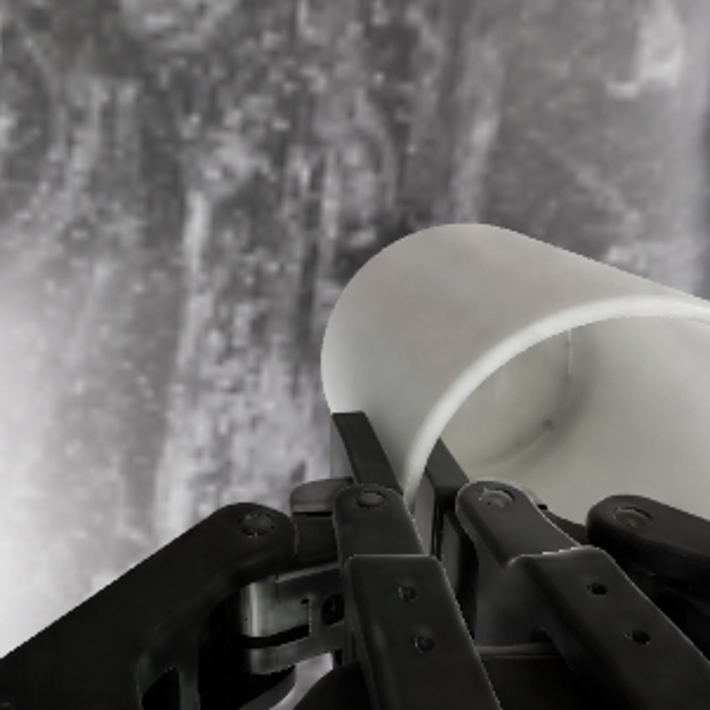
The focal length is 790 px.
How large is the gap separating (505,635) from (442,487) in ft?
0.098

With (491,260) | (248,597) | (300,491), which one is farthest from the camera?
(491,260)

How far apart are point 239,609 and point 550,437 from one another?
145mm

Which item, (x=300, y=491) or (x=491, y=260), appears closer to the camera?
(x=300, y=491)

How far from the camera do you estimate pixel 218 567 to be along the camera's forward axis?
0.349ft

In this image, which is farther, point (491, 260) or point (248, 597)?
point (491, 260)

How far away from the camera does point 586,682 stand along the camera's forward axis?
92 mm

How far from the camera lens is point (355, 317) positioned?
0.204 metres

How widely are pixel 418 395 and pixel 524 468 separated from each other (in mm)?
105

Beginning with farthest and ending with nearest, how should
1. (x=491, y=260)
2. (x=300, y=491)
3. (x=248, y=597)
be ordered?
(x=491, y=260), (x=300, y=491), (x=248, y=597)

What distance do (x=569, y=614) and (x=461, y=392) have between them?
0.158ft

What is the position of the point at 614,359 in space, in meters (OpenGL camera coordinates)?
(0.067, 0.000, -0.224)

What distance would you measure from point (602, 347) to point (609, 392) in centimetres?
1.2

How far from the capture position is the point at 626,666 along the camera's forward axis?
0.088 metres

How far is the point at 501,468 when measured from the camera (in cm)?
24.4

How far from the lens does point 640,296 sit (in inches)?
5.50

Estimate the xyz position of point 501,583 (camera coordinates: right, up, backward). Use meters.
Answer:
(0.019, -0.030, -0.114)

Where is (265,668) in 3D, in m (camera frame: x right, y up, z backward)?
(-0.014, -0.045, -0.120)

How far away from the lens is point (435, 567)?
10.2cm

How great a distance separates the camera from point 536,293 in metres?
0.149

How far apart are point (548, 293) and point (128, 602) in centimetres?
9.0

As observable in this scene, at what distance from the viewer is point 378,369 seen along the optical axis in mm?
171
